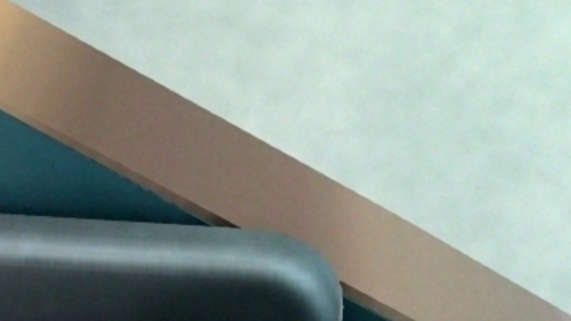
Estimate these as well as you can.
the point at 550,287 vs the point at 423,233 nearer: point at 423,233
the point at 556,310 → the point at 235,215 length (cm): 5.6
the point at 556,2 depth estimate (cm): 92.9
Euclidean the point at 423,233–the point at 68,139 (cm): 5.5
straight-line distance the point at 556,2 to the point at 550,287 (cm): 27.8
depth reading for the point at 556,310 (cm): 16.4
